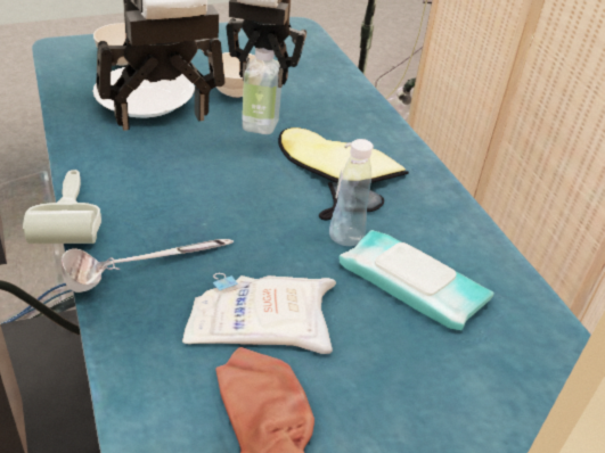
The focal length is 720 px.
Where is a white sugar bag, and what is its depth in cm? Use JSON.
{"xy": [278, 318], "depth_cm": 100.7}
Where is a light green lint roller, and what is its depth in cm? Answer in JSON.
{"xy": [48, 223], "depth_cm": 111.7}
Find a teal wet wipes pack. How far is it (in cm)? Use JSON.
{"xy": [459, 299], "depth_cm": 105.2}
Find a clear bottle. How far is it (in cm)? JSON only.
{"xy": [263, 79], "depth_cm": 124.2}
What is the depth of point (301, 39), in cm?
119.4
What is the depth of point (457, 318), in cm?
102.7
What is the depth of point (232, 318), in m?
1.019
